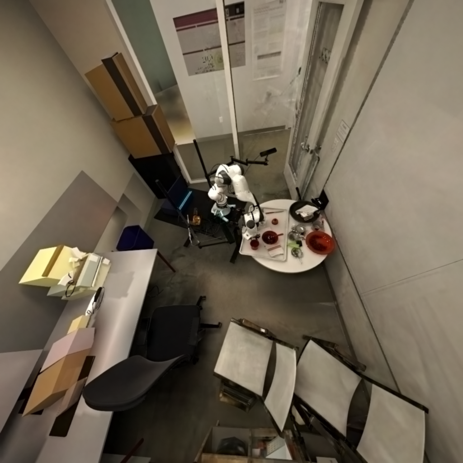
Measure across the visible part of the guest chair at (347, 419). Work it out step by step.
Real size ≈ 53.1 cm
Opposite edges: (330, 444), (375, 381)
Size in pixels = sqrt((375 - 330)^2 + (444 - 381)^2) = 77 px
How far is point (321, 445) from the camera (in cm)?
125.2
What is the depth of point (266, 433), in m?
1.32
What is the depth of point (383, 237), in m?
1.09
